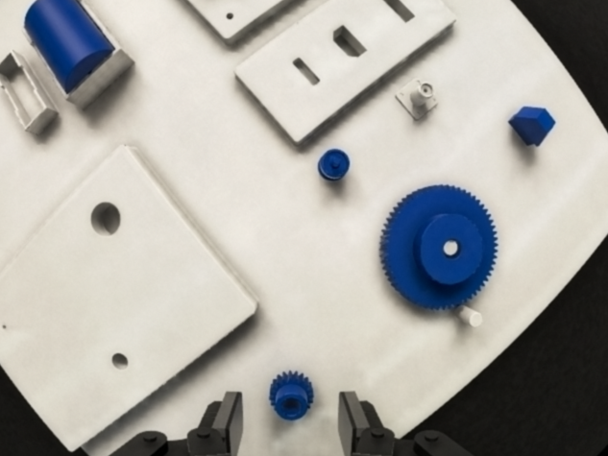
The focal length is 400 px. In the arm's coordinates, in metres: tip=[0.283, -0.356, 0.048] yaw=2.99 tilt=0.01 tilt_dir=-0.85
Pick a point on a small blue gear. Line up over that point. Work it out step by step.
Small blue gear: pixel (292, 389)
Spot straight below the gripper: (290, 387)
Offset right in the image ≈ 0.000 m
Offset up in the image ≈ 0.006 m
Image right, in the arm's axes = (cos(yaw), sin(yaw)) = (cos(2.99), sin(2.99)) = (-0.989, 0.151)
Image up, in the arm's axes = (-sin(yaw), cos(yaw)) = (-0.151, -0.989)
Move = offset right * image right + offset up * image up = 0.000 * (-0.989, 0.151) + 0.006 * (-0.151, -0.989) = (-0.001, -0.006) m
New position = tip + move = (0.283, -0.356) + (-0.001, -0.006) = (0.282, -0.362) m
Length of the move = sqrt((-0.001)^2 + (-0.006)^2) = 0.006 m
Lined up already (within 0.02 m)? 0.006 < 0.02, so yes
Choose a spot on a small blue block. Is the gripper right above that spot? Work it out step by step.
Small blue block: pixel (536, 122)
Spot straight below the gripper: (290, 387)
Offset right in the image ≈ 0.125 m
Offset up in the image ≈ 0.136 m
Image right, in the arm's axes = (cos(yaw), sin(yaw)) = (cos(2.99), sin(2.99)) = (-0.989, 0.151)
Image up, in the arm's axes = (-sin(yaw), cos(yaw)) = (-0.151, -0.989)
Move = offset right * image right + offset up * image up = 0.125 * (-0.989, 0.151) + 0.136 * (-0.151, -0.989) = (-0.144, -0.116) m
New position = tip + move = (0.283, -0.356) + (-0.144, -0.116) = (0.139, -0.472) m
Length of the move = sqrt((-0.144)^2 + (-0.116)^2) = 0.185 m
Lined up (within 0.02 m)? 0.185 >= 0.02, so no
